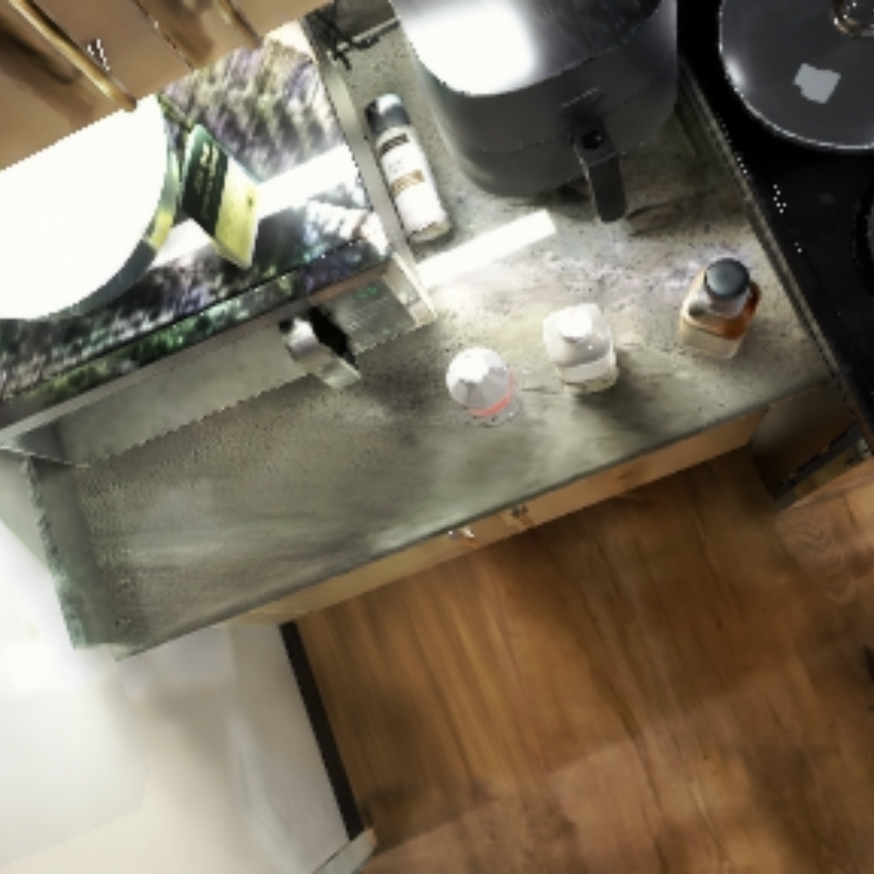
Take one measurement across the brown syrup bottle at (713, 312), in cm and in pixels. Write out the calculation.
True size ≈ 6.5 cm
Opposite edges: (683, 302), (748, 324)
Apparent size = √((748 − 683)² + (324 − 302)²) = 69 px
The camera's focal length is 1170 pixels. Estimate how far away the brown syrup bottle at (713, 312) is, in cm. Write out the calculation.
Distance from the camera = focal length × true size / apparent size = 1170 × 6.5 / 69 = 110.2 cm
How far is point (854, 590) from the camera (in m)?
1.985
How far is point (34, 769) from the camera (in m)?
1.169
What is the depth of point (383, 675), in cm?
220.4
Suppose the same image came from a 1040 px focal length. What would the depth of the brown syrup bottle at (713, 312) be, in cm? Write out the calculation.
Distance from the camera = focal length × true size / apparent size = 1040 × 6.5 / 69 = 98.0 cm
